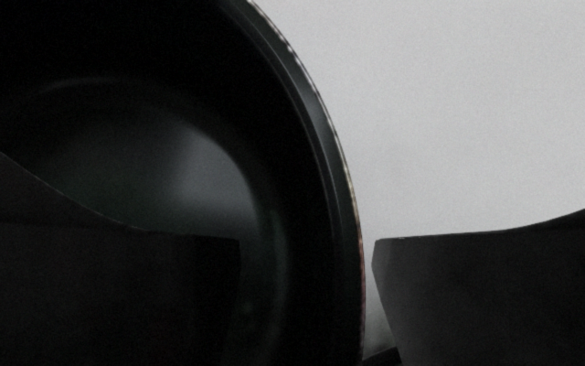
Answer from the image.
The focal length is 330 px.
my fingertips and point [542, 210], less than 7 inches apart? yes
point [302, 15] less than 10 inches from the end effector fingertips yes
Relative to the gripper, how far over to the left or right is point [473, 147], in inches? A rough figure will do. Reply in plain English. Probably 3 inches to the right.
